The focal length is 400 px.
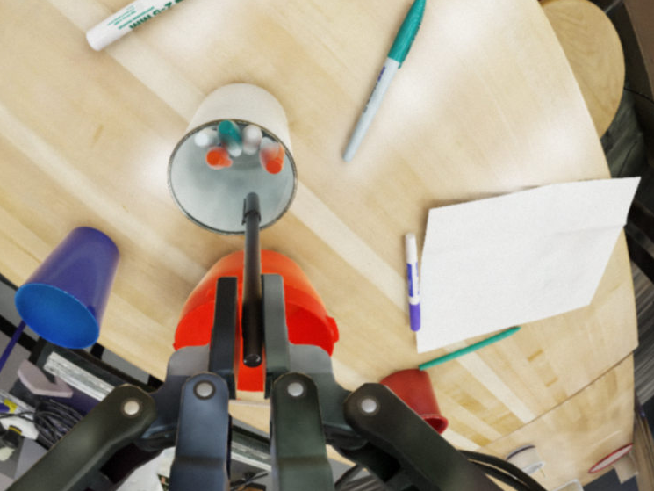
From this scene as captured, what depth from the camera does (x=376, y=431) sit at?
9.2 cm

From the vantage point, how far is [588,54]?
0.596 metres

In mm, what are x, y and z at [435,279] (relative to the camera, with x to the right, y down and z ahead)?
(117, 38, 419)

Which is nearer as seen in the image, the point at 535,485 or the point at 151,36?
the point at 535,485

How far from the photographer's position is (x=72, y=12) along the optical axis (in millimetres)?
216

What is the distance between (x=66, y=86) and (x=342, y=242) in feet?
0.922

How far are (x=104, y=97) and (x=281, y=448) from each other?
29.0 centimetres

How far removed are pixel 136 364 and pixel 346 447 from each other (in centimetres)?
44.9

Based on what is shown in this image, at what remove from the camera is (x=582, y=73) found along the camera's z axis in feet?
2.028

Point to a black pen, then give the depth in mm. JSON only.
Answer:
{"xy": [252, 288], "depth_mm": 139}

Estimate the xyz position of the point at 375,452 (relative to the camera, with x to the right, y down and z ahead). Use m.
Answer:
(0.017, 0.062, 0.109)

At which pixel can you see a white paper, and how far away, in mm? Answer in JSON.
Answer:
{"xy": [478, 265], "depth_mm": 417}

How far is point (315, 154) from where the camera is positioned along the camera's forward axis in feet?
1.040

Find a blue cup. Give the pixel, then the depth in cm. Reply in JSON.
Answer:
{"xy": [59, 305], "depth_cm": 31.8}

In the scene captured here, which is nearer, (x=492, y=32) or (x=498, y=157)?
(x=492, y=32)

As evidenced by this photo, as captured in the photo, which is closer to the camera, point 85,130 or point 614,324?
point 85,130

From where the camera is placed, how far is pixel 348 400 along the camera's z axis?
9.8 centimetres

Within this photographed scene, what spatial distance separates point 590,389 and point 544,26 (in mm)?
758

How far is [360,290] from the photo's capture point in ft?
1.364

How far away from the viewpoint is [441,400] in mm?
590
